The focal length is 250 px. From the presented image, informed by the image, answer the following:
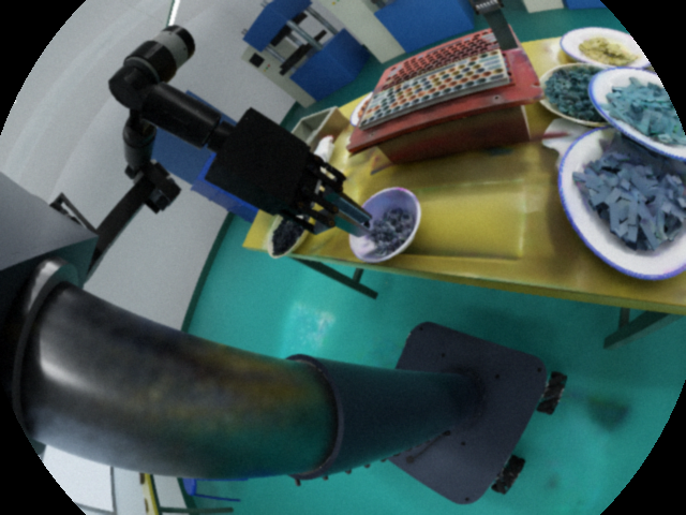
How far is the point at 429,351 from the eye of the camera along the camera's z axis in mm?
731

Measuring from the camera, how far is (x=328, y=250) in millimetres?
507

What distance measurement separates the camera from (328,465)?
0.614 feet

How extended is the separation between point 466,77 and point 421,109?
0.09 metres

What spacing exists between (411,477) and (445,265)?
3.400ft

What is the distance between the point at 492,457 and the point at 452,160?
741 mm

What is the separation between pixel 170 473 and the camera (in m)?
0.10

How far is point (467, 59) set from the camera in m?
0.29

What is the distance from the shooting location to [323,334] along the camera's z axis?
149.0cm

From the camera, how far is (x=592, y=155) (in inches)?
7.35

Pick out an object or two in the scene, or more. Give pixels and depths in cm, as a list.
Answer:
- keyboard (472,76): 27.1 cm

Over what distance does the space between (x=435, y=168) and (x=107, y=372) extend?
48.0 centimetres

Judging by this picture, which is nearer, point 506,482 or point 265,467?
point 265,467

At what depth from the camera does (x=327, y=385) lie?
0.23 m

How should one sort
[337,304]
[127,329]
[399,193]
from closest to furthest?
1. [127,329]
2. [399,193]
3. [337,304]

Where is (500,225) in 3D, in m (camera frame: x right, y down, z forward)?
(0.201, -0.041, 0.277)

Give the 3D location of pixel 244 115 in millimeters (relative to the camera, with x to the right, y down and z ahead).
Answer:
(-109, -158, 234)

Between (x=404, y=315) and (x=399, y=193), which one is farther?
(x=404, y=315)
